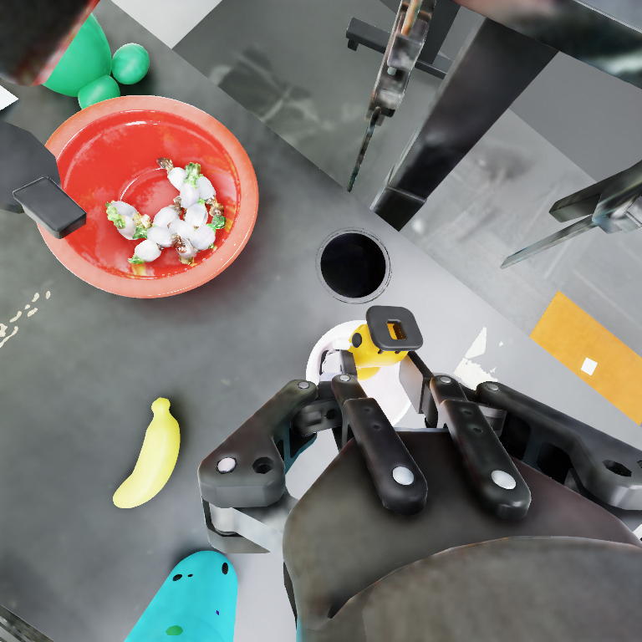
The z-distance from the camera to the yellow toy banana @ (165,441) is 0.234 m.
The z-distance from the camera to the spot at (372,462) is 0.074 m.
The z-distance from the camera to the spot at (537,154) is 1.198 m.
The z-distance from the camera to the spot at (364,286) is 0.327 m.
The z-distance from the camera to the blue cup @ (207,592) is 0.207 m.
